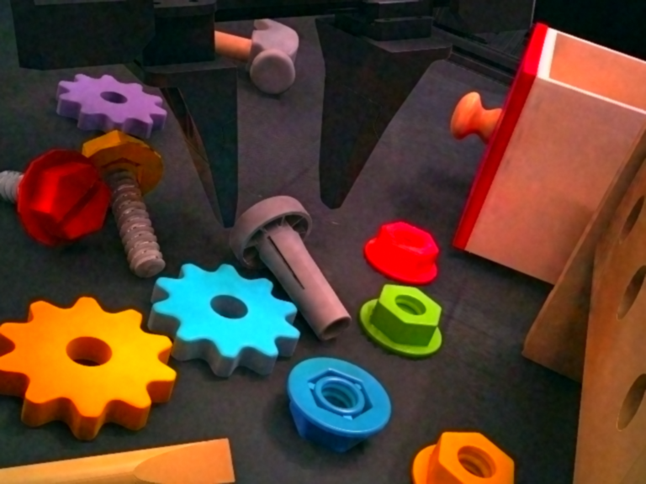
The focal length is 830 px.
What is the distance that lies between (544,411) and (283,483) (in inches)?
4.71

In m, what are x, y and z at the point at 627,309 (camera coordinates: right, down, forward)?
(0.085, 0.019, 0.230)

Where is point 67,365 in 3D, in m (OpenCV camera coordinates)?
(-0.075, 0.036, 0.242)

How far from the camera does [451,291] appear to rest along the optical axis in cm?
37.0

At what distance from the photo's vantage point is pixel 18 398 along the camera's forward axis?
0.24 metres

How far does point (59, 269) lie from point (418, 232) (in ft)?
0.53

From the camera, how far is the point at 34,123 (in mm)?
381

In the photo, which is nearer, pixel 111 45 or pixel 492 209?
pixel 111 45

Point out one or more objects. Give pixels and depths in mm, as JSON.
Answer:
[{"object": "hammer", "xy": [275, 58], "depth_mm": 487}, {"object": "blue gear", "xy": [218, 338], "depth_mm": 274}, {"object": "nail", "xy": [270, 219], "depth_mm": 312}, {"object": "blue nut", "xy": [343, 392], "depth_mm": 271}, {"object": "yellow headed bolt", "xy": [136, 177], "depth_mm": 332}, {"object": "green nut", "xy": [398, 306], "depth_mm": 331}]

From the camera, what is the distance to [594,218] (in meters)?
0.32

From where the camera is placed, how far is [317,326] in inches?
11.85

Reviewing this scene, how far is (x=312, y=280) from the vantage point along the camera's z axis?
1.008 feet

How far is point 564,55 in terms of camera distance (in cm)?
44.8

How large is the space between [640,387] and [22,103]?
316 mm

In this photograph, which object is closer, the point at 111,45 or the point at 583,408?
the point at 583,408

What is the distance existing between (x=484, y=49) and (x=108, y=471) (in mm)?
564

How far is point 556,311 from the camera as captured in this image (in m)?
0.33
